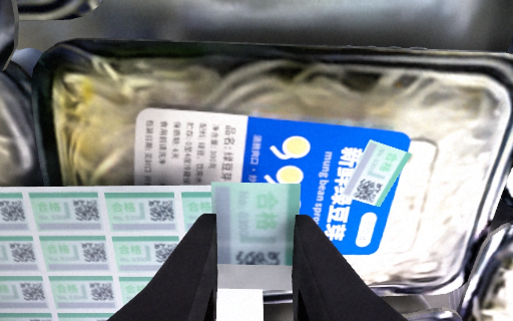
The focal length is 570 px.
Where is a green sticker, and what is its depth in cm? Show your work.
Location: (258, 220)
Edge pixels: (217, 235), (293, 236)
Apparent span = √((293 − 217)² + (236 − 235)²) = 76 px
Physical span ≈ 1.5 cm
Depth = focal length × physical span ÷ apparent span = 570 × 1.5 ÷ 76 = 11.2 cm
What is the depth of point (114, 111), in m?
0.21
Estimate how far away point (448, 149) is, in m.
0.21
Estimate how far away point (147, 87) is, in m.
0.21
